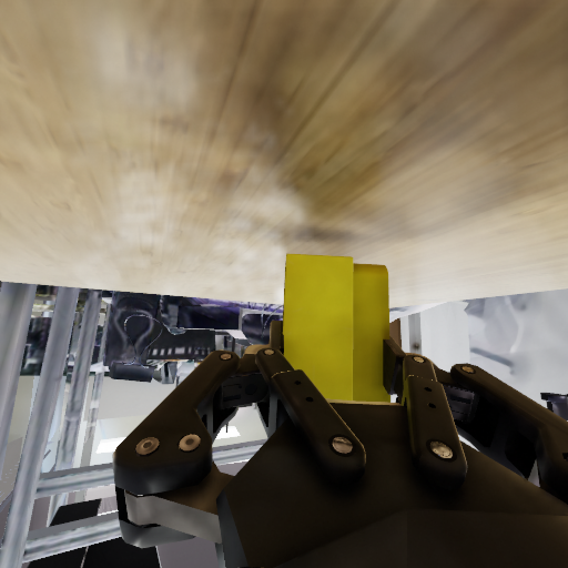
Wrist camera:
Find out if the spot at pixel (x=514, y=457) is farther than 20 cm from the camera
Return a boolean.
false

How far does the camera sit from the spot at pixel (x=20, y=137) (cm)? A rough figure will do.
9 cm

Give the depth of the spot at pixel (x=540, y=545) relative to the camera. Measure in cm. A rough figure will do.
3 cm

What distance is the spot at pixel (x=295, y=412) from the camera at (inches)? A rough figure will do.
3 in

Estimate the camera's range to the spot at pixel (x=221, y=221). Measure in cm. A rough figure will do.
15 cm

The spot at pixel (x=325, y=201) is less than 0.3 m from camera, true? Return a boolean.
true

